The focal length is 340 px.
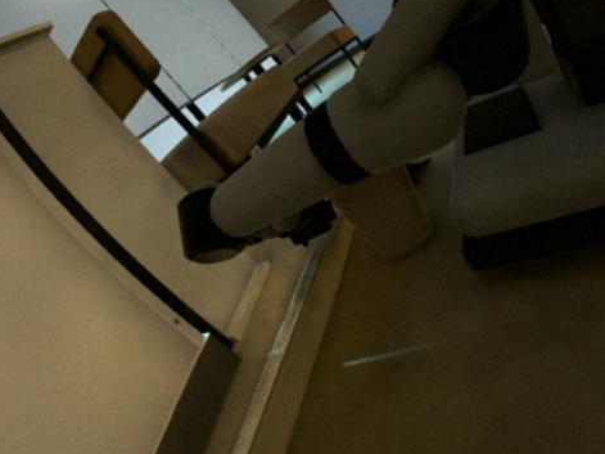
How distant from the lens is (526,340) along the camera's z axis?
0.409m

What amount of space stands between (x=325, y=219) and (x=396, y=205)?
0.907ft

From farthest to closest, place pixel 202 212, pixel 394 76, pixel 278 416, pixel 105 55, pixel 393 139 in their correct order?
1. pixel 105 55
2. pixel 278 416
3. pixel 202 212
4. pixel 393 139
5. pixel 394 76

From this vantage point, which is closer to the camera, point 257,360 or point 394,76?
point 394,76

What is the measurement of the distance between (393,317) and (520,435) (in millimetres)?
352

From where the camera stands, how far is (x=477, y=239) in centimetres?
49.1

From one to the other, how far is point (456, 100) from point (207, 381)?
0.644 meters

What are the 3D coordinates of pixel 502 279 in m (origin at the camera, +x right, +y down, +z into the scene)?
(0.358, 0.091, 0.519)

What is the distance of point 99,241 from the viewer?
59.5 cm

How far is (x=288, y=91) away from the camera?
114.2 cm

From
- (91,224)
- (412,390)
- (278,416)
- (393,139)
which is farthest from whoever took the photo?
(91,224)

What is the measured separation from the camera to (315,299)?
2.473 feet

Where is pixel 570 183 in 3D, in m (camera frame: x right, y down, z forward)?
(0.359, -0.062, 0.346)

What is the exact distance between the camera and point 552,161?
37.1 centimetres

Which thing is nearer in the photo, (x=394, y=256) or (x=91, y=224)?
(x=91, y=224)

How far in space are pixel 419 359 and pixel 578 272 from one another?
314 mm

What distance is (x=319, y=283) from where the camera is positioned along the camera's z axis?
2.566 feet

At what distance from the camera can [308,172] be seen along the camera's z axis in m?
0.225

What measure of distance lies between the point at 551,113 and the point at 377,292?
0.514 metres

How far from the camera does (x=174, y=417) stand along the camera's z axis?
515mm

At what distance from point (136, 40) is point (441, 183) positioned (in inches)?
34.34

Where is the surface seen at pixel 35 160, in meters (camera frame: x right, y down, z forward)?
(-0.544, -0.142, 0.522)

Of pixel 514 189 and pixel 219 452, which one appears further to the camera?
pixel 219 452
